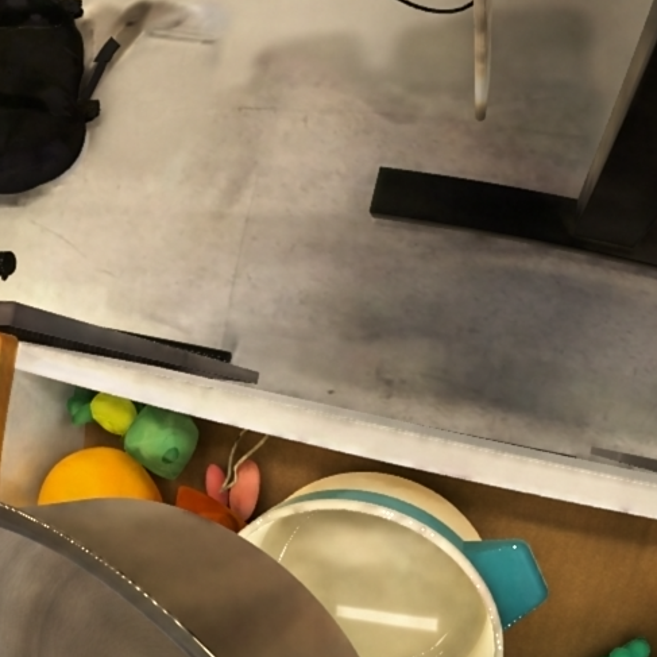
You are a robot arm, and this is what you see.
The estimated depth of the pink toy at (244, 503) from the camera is 11 inches.
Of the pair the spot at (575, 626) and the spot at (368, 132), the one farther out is the spot at (368, 132).
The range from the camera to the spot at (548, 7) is 31 inches.
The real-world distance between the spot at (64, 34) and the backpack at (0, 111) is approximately 7 inches.
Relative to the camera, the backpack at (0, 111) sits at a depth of 35 inches.
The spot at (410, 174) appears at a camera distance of 30 inches.
